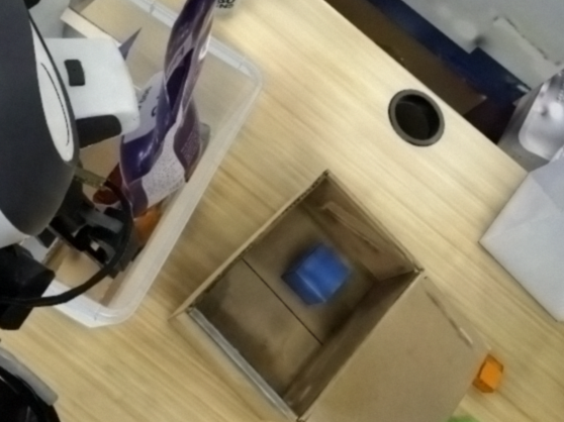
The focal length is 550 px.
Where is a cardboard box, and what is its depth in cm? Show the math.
Location: (286, 356)
Opposite edges: (274, 421), (428, 276)
Span in the image = √((428 − 274)² + (421 − 276)²) = 212 px
Real span ≈ 23.8 cm
Distance = focal length × real span ÷ span in the image = 550 × 23.8 ÷ 212 = 61.7 cm
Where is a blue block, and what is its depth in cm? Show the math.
Location: (312, 276)
Opposite edges: (297, 294), (335, 255)
Span in the image = √((335 − 297)² + (294 − 255)²) = 54 px
Real span ≈ 6.7 cm
Distance = focal length × real span ÷ span in the image = 550 × 6.7 ÷ 54 = 68.2 cm
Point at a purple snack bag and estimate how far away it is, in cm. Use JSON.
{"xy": [147, 166], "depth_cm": 49.6}
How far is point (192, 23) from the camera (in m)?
0.49
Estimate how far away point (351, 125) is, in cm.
78.3
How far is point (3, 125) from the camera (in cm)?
18.2
